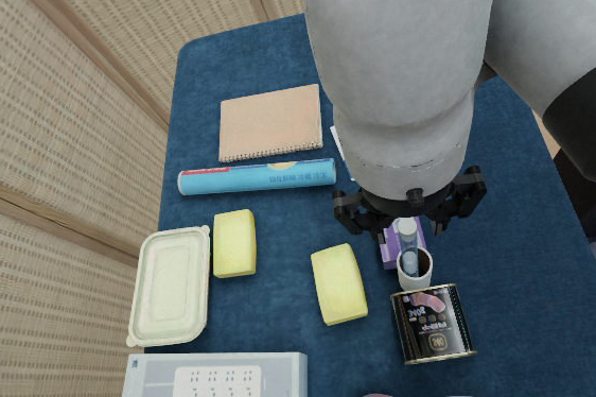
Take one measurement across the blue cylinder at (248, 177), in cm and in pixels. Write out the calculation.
Actual size ≈ 29.9 cm
Endpoints: (177, 184), (336, 170)
Apparent size = √((336 − 177)² + (184 − 170)²) = 160 px
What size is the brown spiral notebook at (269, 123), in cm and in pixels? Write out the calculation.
Actual size ≈ 21.0 cm
Endpoints: (219, 131), (320, 116)
Apparent size = √((320 − 219)² + (131 − 116)²) = 102 px
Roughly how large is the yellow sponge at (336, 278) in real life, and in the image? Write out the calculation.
Actual size ≈ 11.1 cm
Endpoints: (329, 248), (347, 321)
Apparent size = √((347 − 329)² + (321 − 248)²) = 75 px
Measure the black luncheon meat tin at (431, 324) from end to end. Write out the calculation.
Actual size ≈ 9.1 cm
Endpoints: (398, 332), (465, 317)
Apparent size = √((465 − 398)² + (332 − 317)²) = 69 px
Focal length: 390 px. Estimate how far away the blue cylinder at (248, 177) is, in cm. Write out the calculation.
Depth = focal length × actual size / apparent size = 390 × 29.9 / 160 = 72.9 cm
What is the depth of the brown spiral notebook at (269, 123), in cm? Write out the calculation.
Depth = focal length × actual size / apparent size = 390 × 21.0 / 102 = 80.3 cm
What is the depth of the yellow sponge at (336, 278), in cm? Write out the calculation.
Depth = focal length × actual size / apparent size = 390 × 11.1 / 75 = 57.7 cm
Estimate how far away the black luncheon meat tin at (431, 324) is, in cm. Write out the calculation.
Depth = focal length × actual size / apparent size = 390 × 9.1 / 69 = 51.4 cm
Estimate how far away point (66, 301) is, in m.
0.969
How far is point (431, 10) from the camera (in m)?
0.146
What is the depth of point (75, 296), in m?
0.999
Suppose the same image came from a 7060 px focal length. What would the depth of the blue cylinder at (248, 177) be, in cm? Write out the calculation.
Depth = focal length × actual size / apparent size = 7060 × 29.9 / 160 = 1319.3 cm
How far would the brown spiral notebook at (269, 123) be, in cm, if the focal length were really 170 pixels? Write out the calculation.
Depth = focal length × actual size / apparent size = 170 × 21.0 / 102 = 35.0 cm
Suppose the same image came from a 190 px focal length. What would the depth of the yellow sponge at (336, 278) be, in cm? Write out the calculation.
Depth = focal length × actual size / apparent size = 190 × 11.1 / 75 = 28.1 cm
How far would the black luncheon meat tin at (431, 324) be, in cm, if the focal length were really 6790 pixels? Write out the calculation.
Depth = focal length × actual size / apparent size = 6790 × 9.1 / 69 = 895.5 cm
